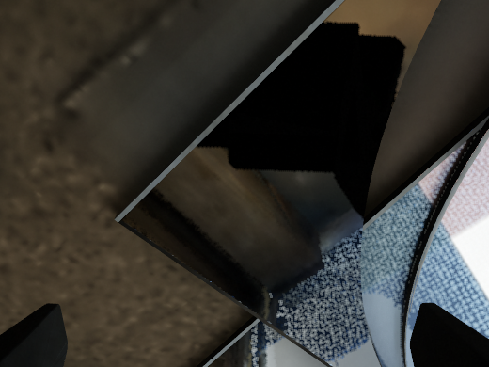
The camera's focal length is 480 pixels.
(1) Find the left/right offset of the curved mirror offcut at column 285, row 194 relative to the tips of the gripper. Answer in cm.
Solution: 1.2 cm to the right
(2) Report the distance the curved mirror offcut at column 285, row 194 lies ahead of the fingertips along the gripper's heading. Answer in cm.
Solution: 2.4 cm
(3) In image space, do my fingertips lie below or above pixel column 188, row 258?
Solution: Below
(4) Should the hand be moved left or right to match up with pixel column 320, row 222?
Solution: Right
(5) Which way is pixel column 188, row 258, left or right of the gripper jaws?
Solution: Left
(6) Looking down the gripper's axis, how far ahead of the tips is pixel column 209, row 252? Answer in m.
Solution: 0.025 m
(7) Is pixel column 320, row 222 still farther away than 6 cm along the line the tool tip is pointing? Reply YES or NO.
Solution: NO
